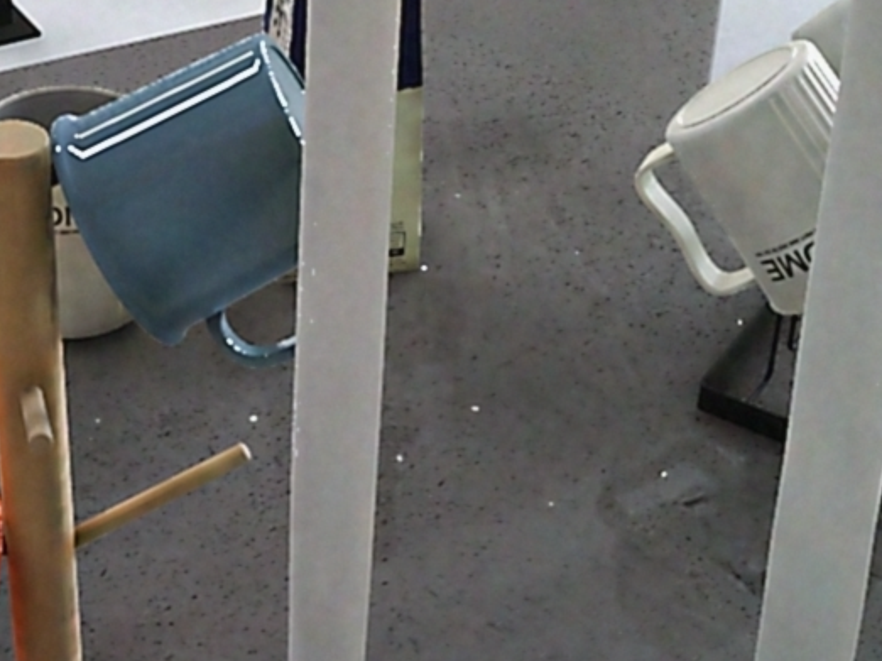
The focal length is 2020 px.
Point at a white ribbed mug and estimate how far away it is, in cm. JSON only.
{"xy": [766, 132], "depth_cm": 85.6}
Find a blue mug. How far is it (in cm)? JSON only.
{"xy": [212, 144], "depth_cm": 55.4}
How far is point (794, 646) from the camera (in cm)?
62.5
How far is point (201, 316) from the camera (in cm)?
58.1
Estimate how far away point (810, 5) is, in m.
1.292
